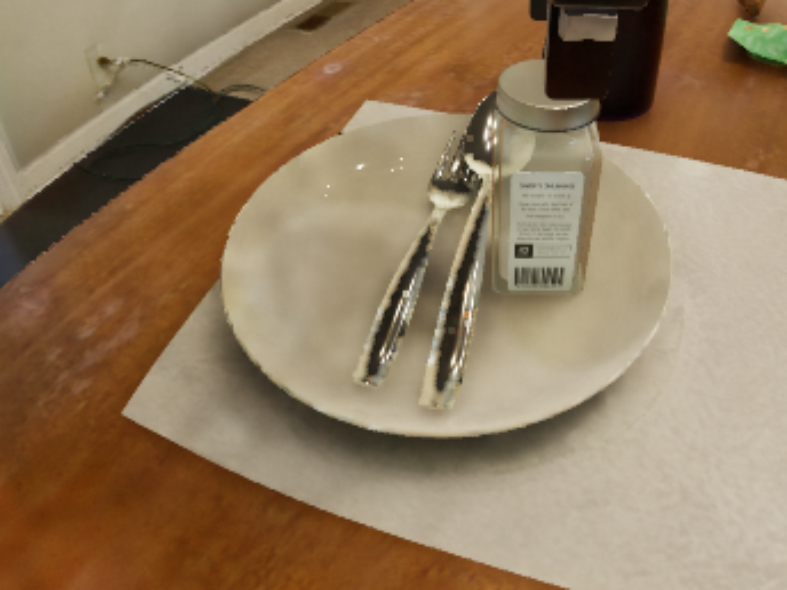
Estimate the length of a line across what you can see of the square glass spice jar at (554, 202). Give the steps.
Real size ≈ 4.5 cm
Endpoints: (492, 202), (597, 202)
Size in pixels = 597 - 492 = 105 px
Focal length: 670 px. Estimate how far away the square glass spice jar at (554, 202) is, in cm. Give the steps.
Distance = focal length * real size / size in pixels = 670 * 4.5 / 105 = 28.7 cm
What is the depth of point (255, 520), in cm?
23.8
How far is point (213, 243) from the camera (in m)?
0.364
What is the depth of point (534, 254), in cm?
29.9
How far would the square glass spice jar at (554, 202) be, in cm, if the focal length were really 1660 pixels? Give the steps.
Distance = focal length * real size / size in pixels = 1660 * 4.5 / 105 = 71.1 cm
